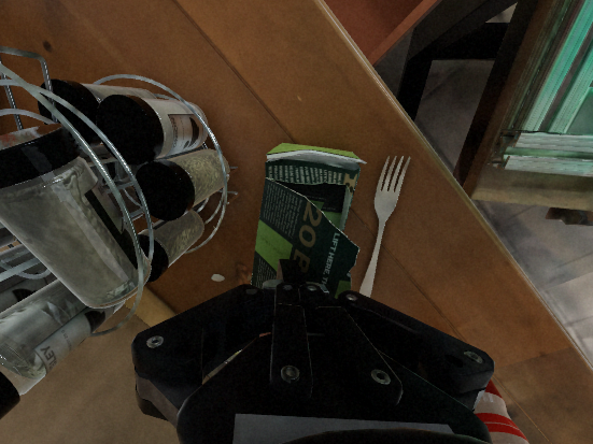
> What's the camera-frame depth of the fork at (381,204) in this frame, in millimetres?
272 mm
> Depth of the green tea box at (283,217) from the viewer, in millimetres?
178 mm
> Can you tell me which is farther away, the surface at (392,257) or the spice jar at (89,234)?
the surface at (392,257)
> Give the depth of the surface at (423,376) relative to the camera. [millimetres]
94 mm
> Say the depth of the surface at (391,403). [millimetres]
66 mm
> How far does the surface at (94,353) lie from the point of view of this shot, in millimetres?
252 mm
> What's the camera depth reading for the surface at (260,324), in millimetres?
117 mm
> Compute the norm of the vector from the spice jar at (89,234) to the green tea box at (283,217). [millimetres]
113 mm
